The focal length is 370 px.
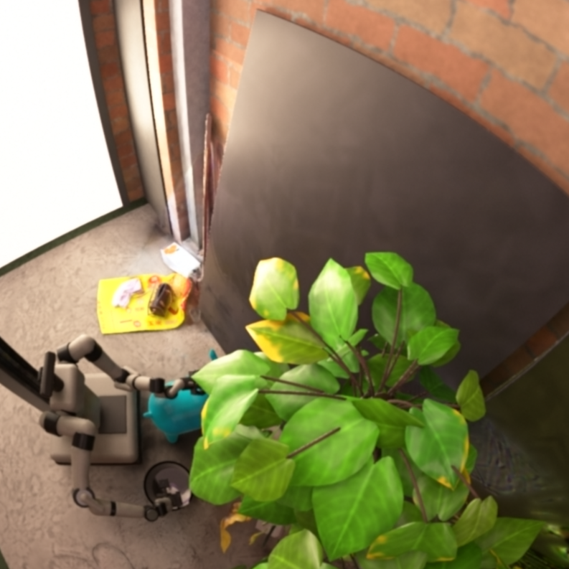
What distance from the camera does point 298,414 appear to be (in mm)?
595

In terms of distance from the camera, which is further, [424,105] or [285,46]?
[285,46]

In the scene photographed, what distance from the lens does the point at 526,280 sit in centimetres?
70.1

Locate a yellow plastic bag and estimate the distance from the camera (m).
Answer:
(107,311), 2.139 m

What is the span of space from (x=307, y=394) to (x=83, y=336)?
117.3 centimetres

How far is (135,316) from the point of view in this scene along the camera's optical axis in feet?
7.064

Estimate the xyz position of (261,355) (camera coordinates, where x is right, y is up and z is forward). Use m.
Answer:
(-0.054, -0.169, 0.877)

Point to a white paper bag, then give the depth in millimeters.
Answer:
(169, 255), 2314 millimeters

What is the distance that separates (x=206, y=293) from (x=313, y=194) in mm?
1076

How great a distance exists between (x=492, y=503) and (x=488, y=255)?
52.6 centimetres

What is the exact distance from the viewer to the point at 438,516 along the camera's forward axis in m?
0.515

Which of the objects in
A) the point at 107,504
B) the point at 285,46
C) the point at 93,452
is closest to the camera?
the point at 285,46

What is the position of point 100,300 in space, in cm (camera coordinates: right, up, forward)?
(-116.8, -10.4, 217.7)

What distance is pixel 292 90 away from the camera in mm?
1032

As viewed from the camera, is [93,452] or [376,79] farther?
[93,452]

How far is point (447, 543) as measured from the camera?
0.437m

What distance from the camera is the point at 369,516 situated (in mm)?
507

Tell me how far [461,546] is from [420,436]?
0.254 metres

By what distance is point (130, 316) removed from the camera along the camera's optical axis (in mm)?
2143
